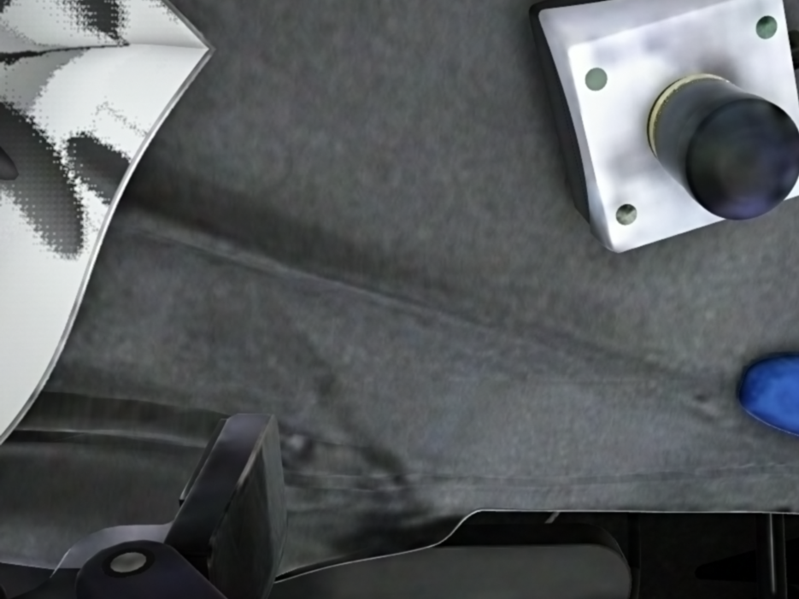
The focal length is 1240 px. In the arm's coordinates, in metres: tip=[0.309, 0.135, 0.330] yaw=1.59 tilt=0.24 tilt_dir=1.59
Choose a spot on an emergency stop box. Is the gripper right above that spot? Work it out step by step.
Emergency stop box: at (711, 68)
Where the gripper would land: (378, 84)
Offset right in the image ≈ 0.100 m
Offset up in the image ≈ 0.012 m
Image right, in the arm's axes = (cos(yaw), sin(yaw)) = (cos(1.59), sin(1.59)) = (-0.019, 1.000)
Image up, in the arm's axes = (-sin(yaw), cos(yaw)) = (-1.000, -0.019)
Move = offset right · image right + offset up · image up = 0.100 · (-0.019, 1.000) + 0.012 · (-1.000, -0.019) = (-0.014, 0.100) m
New position = tip + move = (0.309, 0.135) + (-0.014, 0.100) = (0.295, 0.235) m
Length of the move = √((-0.014)² + 0.100²) = 0.101 m
Lined up (within 0.02 m)? 0.101 ≥ 0.02, so no
